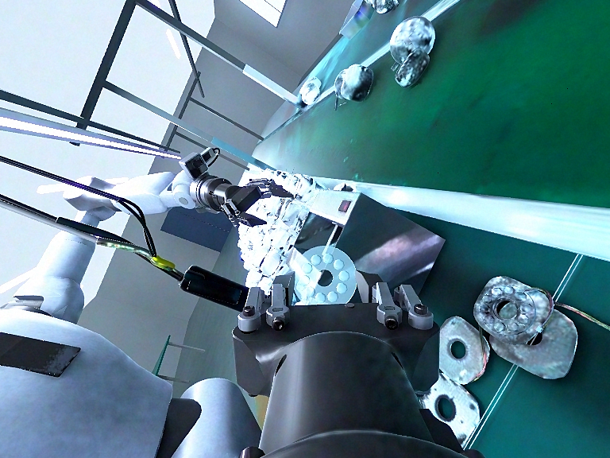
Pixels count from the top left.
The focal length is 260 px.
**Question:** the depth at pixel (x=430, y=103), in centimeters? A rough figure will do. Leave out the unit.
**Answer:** 50

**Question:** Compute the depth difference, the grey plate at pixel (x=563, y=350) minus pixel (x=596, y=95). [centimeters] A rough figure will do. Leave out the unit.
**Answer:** -6

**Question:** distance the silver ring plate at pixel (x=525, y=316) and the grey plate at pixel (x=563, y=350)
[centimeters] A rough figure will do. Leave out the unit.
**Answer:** 3

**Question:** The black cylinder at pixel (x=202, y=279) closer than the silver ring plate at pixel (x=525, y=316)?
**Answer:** nope

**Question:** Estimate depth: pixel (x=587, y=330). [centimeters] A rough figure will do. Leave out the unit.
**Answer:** 20

